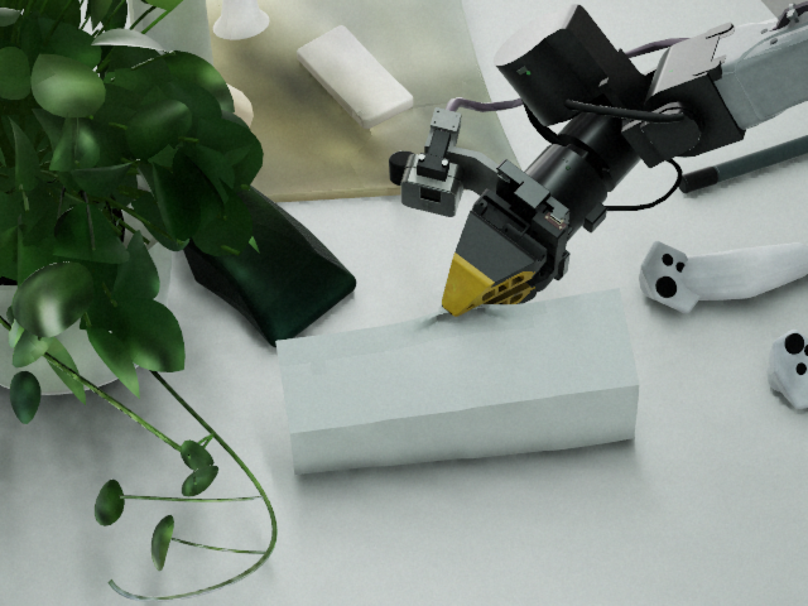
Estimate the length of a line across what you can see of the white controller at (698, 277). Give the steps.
Actual span ≈ 12.7 cm
Endpoints: (639, 277), (799, 278)
Span in the image = √((799 − 639)² + (278 − 277)²) = 160 px
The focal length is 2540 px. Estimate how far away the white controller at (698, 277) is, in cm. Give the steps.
Depth = focal length × actual span / span in the image = 2540 × 12.7 / 160 = 201.6 cm
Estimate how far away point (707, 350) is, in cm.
190.0
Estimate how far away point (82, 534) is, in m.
1.760
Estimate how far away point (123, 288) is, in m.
1.755
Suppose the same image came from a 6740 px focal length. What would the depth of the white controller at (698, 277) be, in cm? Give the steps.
Depth = focal length × actual span / span in the image = 6740 × 12.7 / 160 = 535.0 cm
